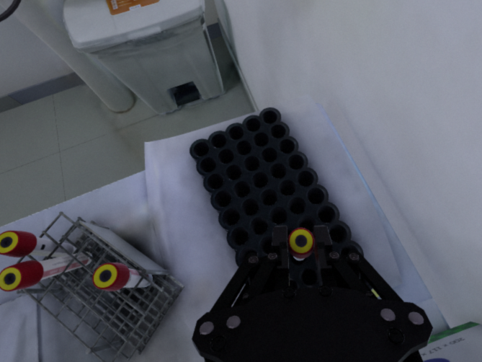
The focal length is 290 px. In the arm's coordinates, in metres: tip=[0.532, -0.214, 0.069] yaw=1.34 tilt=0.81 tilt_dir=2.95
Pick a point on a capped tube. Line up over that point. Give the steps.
Capped tube: pixel (50, 270)
Going straight down, the gripper lands at: (299, 243)
Gap right in the picture ≈ -0.175 m
Gap up in the picture ≈ -0.016 m
Picture right, in the arm's axes = (cos(yaw), sin(yaw)) = (cos(1.34), sin(1.34)) = (0.229, 0.973)
Picture up, in the arm's axes = (-sin(yaw), cos(yaw)) = (-0.973, 0.229)
Move = gap right · picture right + gap up · picture up = -0.175 · (0.229, 0.973) + (-0.016) · (-0.973, 0.229) = (-0.025, -0.174) m
Target = tip + move = (0.532, -0.214) + (-0.025, -0.174) = (0.507, -0.388) m
Distance to move = √((-0.025)² + (-0.174)²) = 0.176 m
Already lined up (within 0.02 m)? 0.176 ≥ 0.02, so no
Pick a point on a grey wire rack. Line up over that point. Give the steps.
Grey wire rack: pixel (135, 261)
Going straight down, the gripper lands at: (299, 243)
Gap right in the picture ≈ -0.125 m
Gap up in the picture ≈ -0.011 m
Picture right, in the arm's axes = (cos(yaw), sin(yaw)) = (cos(1.34), sin(1.34)) = (0.229, 0.973)
Picture up, in the arm's axes = (-sin(yaw), cos(yaw)) = (-0.973, 0.229)
Move = gap right · picture right + gap up · picture up = -0.125 · (0.229, 0.973) + (-0.011) · (-0.973, 0.229) = (-0.018, -0.124) m
Target = tip + move = (0.532, -0.214) + (-0.018, -0.124) = (0.514, -0.338) m
Distance to move = √((-0.018)² + (-0.124)²) = 0.125 m
Already lined up (within 0.02 m)? 0.125 ≥ 0.02, so no
